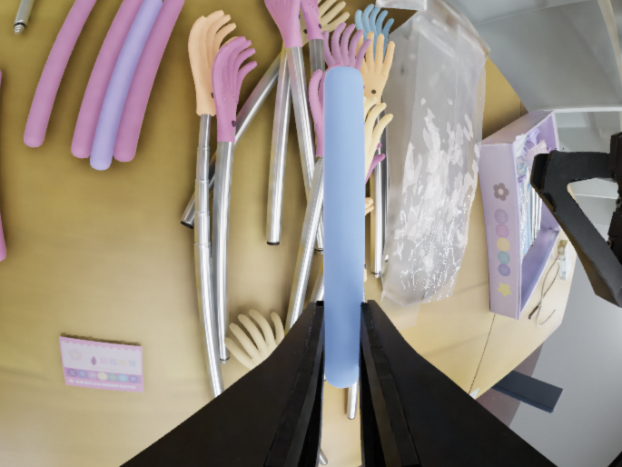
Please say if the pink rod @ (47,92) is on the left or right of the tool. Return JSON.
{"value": "left"}
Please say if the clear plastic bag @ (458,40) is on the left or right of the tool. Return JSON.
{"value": "right"}
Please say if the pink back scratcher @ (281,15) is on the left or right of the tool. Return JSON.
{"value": "left"}
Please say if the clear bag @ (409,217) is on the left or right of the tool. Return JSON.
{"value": "right"}
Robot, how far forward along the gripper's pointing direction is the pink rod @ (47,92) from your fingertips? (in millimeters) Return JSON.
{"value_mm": 37}
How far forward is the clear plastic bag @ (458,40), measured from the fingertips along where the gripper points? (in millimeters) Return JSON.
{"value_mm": 222}
